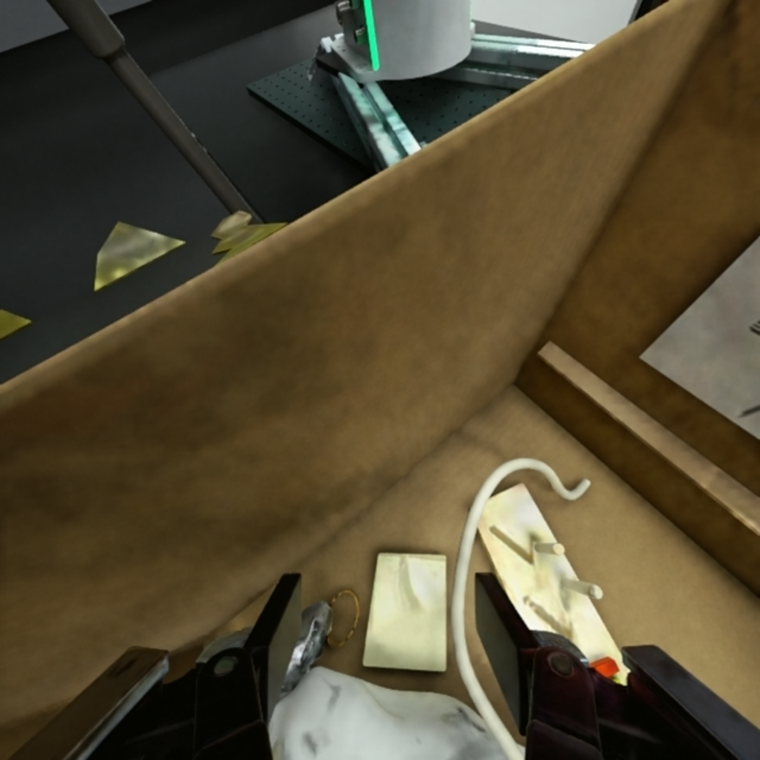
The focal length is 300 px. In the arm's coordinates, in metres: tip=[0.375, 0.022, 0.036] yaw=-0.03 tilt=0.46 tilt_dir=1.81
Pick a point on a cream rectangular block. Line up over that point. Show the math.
Cream rectangular block: at (407, 643)
Going straight down, the gripper lands at: (405, 566)
Offset right in the picture ≈ 0.000 m
Offset up in the picture ≈ -0.047 m
Picture right, in the arm's axes = (cos(yaw), sin(yaw)) = (cos(-0.03), sin(-0.03)) = (1.000, -0.030)
Picture up, in the arm's axes = (-sin(yaw), cos(yaw)) = (0.030, 1.000)
Move = offset right × picture right + offset up × picture up = 0.000 × (1.000, -0.030) + (-0.047) × (0.030, 1.000) = (-0.001, -0.047) m
Goal = tip + move = (0.375, 0.022) + (-0.001, -0.047) = (0.374, -0.025) m
Length of the move = √((-0.001)² + (-0.047)²) = 0.047 m
Lined up already (within 0.02 m)? 0.047 ≥ 0.02, so no
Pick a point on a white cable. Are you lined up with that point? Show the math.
White cable: at (460, 588)
Going straight down, the gripper lands at: (405, 566)
Offset right in the picture ≈ 0.032 m
Offset up in the picture ≈ -0.004 m
Picture right, in the arm's axes = (cos(yaw), sin(yaw)) = (cos(-0.03), sin(-0.03)) = (1.000, -0.030)
Picture up, in the arm's axes = (-sin(yaw), cos(yaw)) = (0.030, 1.000)
Move = offset right × picture right + offset up × picture up = 0.032 × (1.000, -0.030) + (-0.004) × (0.030, 1.000) = (0.032, -0.005) m
Goal = tip + move = (0.375, 0.022) + (0.032, -0.005) = (0.407, 0.017) m
Length of the move = √(0.032² + (-0.005)²) = 0.032 m
Lined up (within 0.02 m)? 0.032 ≥ 0.02, so no
